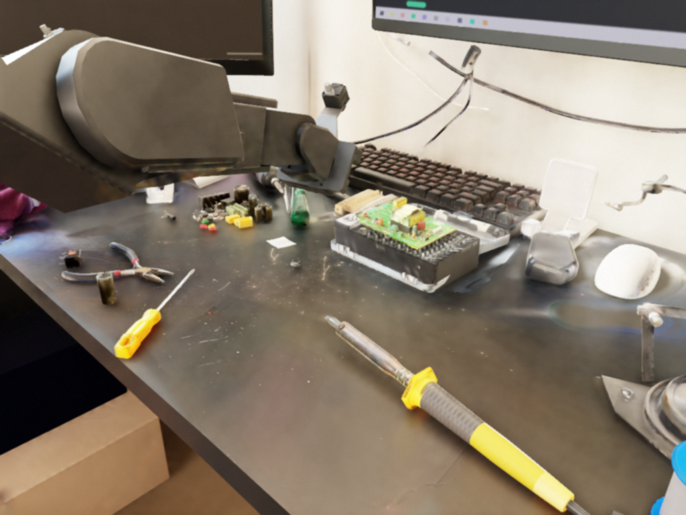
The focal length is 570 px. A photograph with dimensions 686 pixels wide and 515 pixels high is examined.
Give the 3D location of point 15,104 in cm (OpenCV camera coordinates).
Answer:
(-17.6, -8.2, 30.5)

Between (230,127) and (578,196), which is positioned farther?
(578,196)

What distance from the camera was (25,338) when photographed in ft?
3.911

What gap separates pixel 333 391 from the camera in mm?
479

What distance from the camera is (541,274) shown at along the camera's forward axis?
64.1cm

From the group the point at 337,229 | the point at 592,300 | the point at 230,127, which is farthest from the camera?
the point at 337,229

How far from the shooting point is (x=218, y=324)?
567 mm

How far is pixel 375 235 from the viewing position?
26.32 inches

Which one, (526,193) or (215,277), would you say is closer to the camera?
(215,277)

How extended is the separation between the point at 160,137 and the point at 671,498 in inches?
15.68

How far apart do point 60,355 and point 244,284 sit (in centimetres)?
71.7

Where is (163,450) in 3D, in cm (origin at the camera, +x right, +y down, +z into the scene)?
(-40.6, 43.6, 128.4)

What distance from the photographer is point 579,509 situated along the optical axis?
36.6 centimetres

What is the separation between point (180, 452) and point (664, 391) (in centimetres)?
121.1

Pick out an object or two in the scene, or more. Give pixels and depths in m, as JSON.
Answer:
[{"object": "white phone stand", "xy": [564, 212], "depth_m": 0.727}, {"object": "soldering iron", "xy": [515, 463], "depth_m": 0.391}, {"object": "green circuit board", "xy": [398, 215], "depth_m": 0.645}, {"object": "white mouse", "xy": [644, 270], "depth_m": 0.617}]

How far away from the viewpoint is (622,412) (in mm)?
456

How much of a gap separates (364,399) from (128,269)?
0.333 m

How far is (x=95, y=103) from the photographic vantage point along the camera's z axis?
33.1 cm
